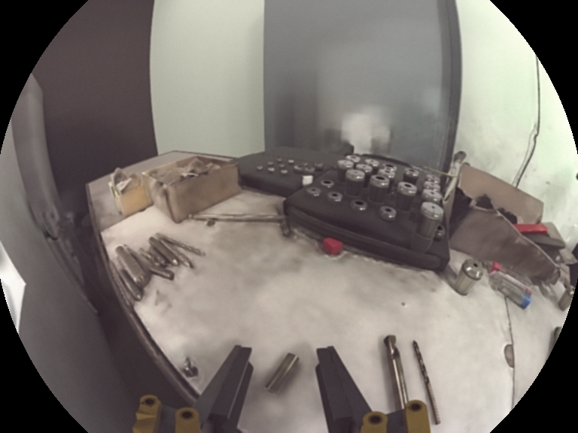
For this image, determine the depth of the small open carton at [132, 202]. Tell me briefly. Depth: 0.335m.
For this image, determine the depth of the short steel rod at [289, 362]. Tell me briefly. Depth: 0.124m.
For this image, determine the depth of the steel end mill at [399, 404]. Tell me briefly. Depth: 0.084m.
For this image, determine the depth of the spot at [506, 277]. Tell me briefly. Depth: 0.159m.
For this image, determine the depth of the cardboard box at [207, 184]. Tell me briefly. Depth: 0.339m.
For this image, determine the depth of the spot at [221, 192]. Tell me briefly. Depth: 0.374m.
Taking depth into account, what's the distance between the spot at [506, 277] and the tray collet at [408, 198]? Tell me briefly. Estimated: 0.200m.
What distance is there between the steel end mill at [399, 404] and the short steel rod at [289, 362]? Answer in a sentence. My estimate is 0.091m.
